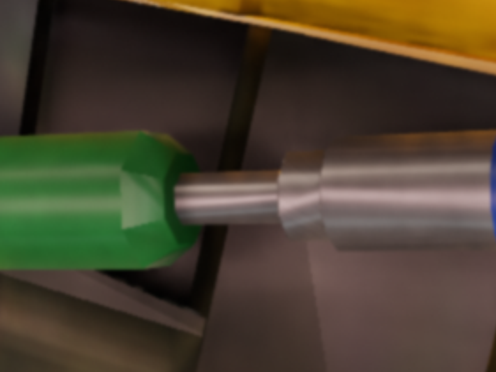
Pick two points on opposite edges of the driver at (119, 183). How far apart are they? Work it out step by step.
Actual size ≈ 2.4 cm
Endpoints: (119, 132), (119, 269)
Size in the image = 269 - 132 = 137 px
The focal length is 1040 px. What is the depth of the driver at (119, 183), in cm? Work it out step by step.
Distance = focal length * actual size / size in the image = 1040 * 2.4 / 137 = 18.2 cm
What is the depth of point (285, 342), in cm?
19.3
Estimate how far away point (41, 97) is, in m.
0.226
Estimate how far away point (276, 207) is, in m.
0.173
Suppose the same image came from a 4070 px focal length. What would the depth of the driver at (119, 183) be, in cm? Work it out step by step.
Distance = focal length * actual size / size in the image = 4070 * 2.4 / 137 = 71.3 cm
